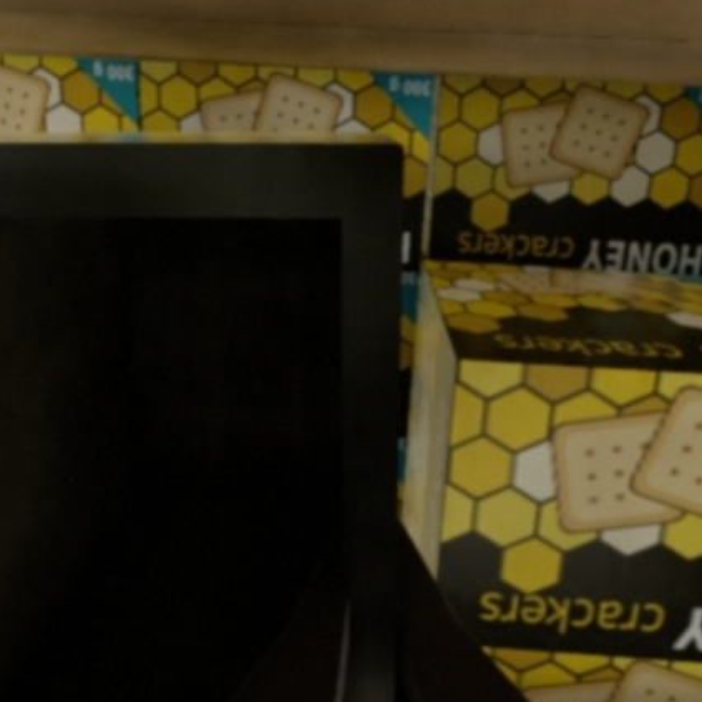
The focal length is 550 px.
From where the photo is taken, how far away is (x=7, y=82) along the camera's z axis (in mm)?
249

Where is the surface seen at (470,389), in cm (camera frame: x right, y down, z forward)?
(3.5, 0.9, 16.4)

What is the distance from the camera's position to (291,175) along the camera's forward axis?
68mm

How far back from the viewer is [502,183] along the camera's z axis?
0.846ft

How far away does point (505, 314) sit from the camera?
7.88 inches

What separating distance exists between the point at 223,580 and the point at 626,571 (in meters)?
0.12

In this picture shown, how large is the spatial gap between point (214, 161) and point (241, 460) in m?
0.17

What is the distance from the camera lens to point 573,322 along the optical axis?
19.5cm

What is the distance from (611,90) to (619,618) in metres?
0.21

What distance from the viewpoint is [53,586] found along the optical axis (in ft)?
0.56

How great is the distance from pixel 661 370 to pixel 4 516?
17.6cm

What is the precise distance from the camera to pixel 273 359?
20.4 cm

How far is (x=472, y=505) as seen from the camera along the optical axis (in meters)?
0.18

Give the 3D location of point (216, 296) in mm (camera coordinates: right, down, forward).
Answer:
(-48, -22, 195)

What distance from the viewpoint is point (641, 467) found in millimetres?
171

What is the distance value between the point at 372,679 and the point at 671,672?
150 mm

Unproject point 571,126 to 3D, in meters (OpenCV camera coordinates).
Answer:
(0.106, -0.109, 0.246)

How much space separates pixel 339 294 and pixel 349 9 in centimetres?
10.3
